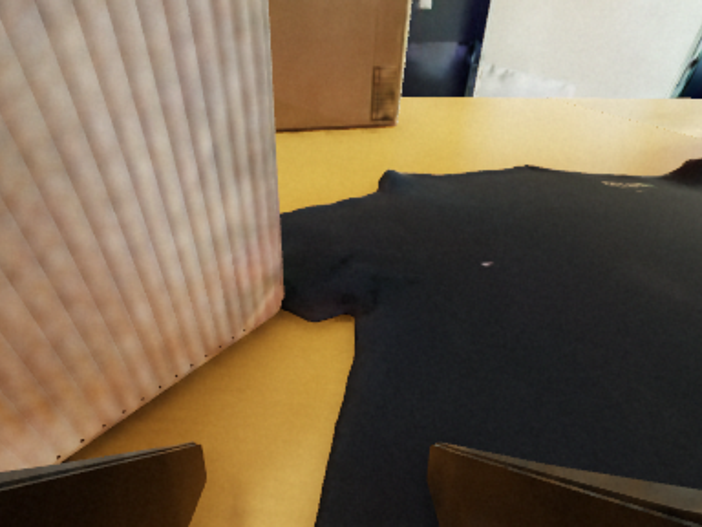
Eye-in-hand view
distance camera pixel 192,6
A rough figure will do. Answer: ~3in
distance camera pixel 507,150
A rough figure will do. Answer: ~18in
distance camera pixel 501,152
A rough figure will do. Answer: ~17in
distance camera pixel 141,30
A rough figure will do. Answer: ~3in
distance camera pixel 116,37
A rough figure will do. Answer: ~3in
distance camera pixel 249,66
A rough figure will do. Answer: ~4in
